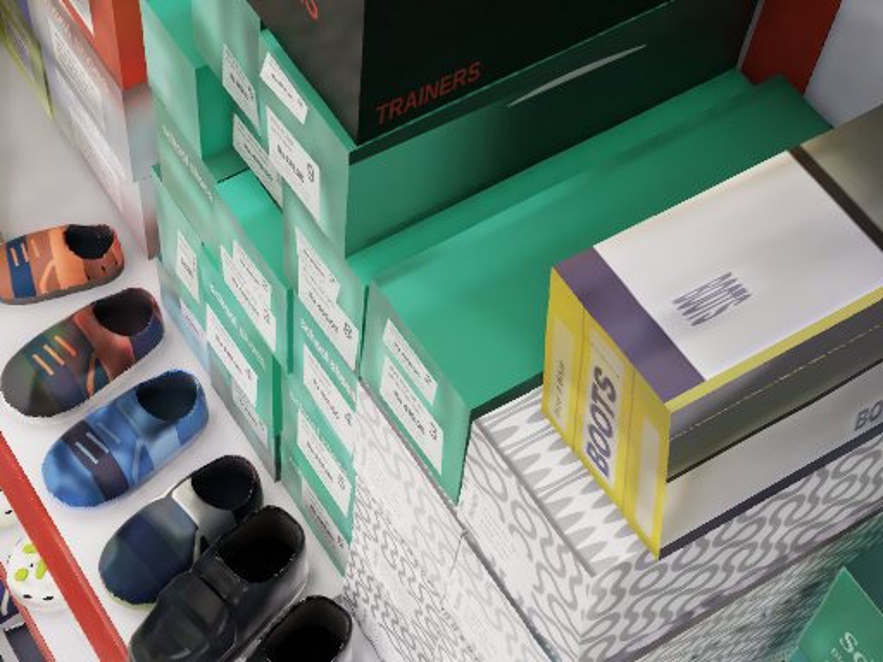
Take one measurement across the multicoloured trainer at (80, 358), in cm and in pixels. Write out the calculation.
True size ≈ 15.3 cm
Opposite edges: (8, 410), (157, 303)
Size in the image = sqrt((157 - 8)^2 + (410 - 303)^2) = 183 px
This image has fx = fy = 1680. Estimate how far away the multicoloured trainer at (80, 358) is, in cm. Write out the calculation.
Distance from the camera = focal length * true size / size in the image = 1680 * 15.3 / 183 = 140.5 cm
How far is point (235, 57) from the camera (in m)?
1.02
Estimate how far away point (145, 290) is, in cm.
144.8
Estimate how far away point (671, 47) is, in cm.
102.6
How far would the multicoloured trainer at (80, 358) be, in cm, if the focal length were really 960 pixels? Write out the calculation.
Distance from the camera = focal length * true size / size in the image = 960 * 15.3 / 183 = 80.3 cm
